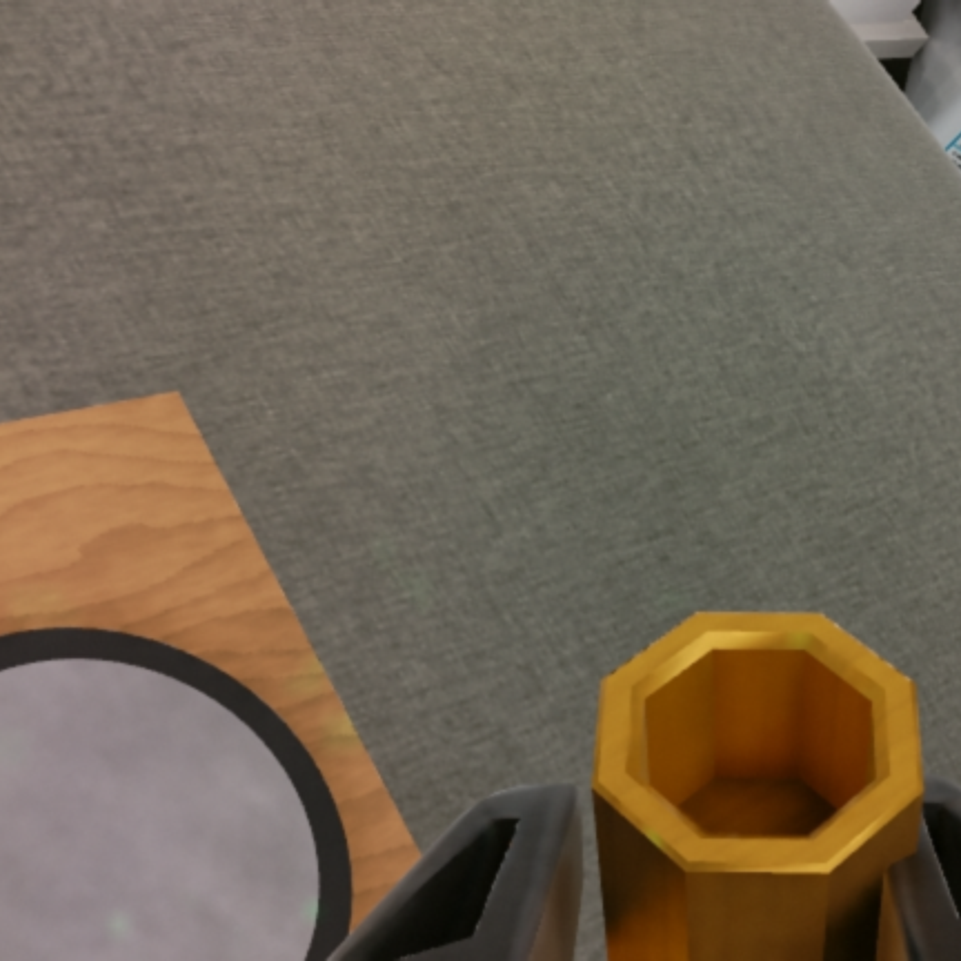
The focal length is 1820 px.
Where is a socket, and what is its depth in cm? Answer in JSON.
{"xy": [790, 817], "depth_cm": 9.4}
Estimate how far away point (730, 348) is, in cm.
52.5
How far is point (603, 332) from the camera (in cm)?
49.6
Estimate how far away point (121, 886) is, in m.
0.245
